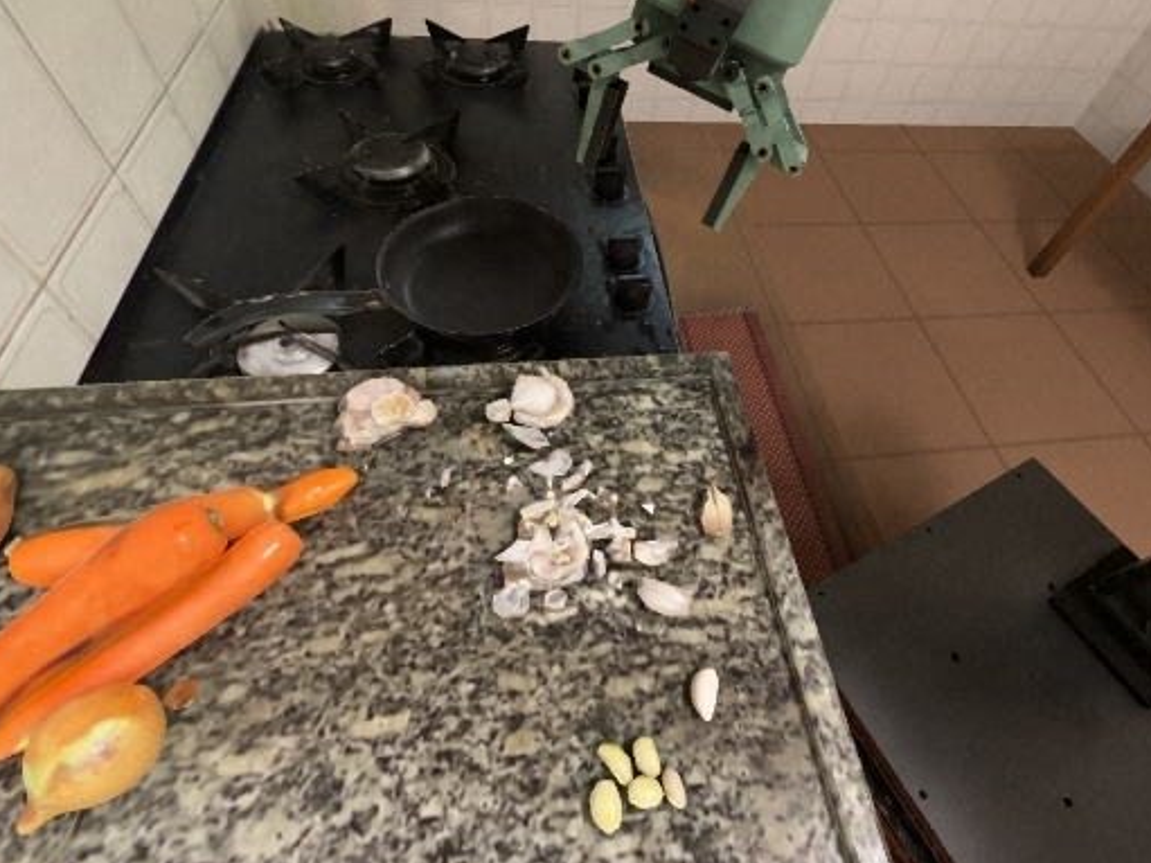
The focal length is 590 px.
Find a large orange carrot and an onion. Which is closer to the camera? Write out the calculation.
Large orange carrot: at (165, 548), depth ≈ 29.8 cm
Onion: at (91, 755), depth ≈ 25.7 cm
Compare the depths: 25.7 < 29.8
Closer: onion
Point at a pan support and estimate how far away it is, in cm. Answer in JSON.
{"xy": [514, 77], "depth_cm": 84.0}
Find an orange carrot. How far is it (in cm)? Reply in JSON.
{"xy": [255, 566], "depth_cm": 32.7}
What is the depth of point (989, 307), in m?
1.844
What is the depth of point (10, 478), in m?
0.345
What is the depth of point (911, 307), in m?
1.810
